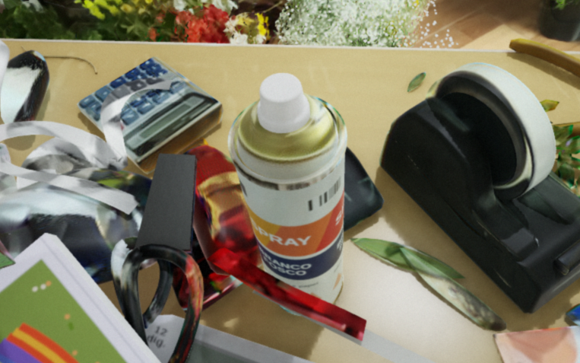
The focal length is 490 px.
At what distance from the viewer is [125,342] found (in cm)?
29.4

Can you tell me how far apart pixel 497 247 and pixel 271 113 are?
8.37 inches

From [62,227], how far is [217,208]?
0.11 m

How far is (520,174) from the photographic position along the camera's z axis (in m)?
0.32

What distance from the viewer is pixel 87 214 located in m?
0.36

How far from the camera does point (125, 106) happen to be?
492 millimetres

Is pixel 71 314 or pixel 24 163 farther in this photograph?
pixel 24 163

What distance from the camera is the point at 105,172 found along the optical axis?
1.329 ft

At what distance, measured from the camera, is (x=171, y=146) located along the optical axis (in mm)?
460

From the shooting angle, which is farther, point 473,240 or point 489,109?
point 473,240

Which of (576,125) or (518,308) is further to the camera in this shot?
(576,125)

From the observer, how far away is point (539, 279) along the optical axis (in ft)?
1.08

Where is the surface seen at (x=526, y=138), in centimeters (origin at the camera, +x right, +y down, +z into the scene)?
(14.6, -2.6, 30.1)

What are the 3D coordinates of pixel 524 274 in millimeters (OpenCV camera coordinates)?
(159, 63, 333)

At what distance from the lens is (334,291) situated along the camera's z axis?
36.2 centimetres

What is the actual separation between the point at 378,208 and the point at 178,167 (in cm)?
16.6

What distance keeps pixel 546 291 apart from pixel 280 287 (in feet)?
0.60
